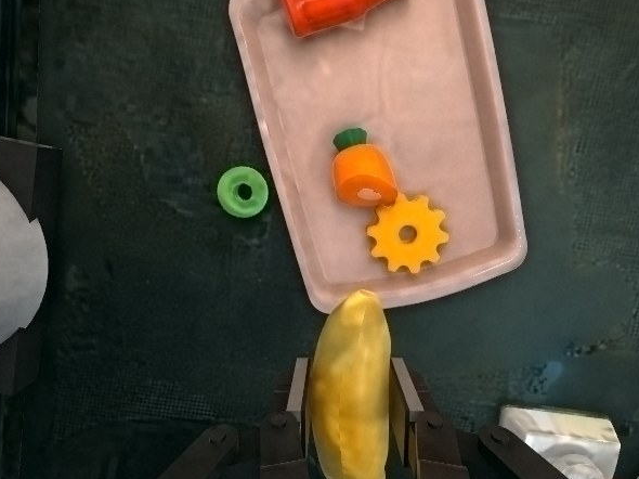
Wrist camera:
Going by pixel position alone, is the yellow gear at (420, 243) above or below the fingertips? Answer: The yellow gear at (420, 243) appears above the fingertips in the image.
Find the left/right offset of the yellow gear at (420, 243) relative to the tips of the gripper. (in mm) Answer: Around 51 mm right.
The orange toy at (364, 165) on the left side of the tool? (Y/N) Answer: N.
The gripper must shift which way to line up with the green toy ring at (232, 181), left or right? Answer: Left!
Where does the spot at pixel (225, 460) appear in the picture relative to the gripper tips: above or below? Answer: The spot at pixel (225, 460) appears below the gripper tips in the picture.
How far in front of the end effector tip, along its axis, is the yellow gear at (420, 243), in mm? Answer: Roughly 78 mm ahead of the tips.
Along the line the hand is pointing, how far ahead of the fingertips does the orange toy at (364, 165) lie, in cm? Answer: 5.1 cm forward.
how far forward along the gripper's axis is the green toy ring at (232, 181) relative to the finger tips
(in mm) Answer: About 78 mm.
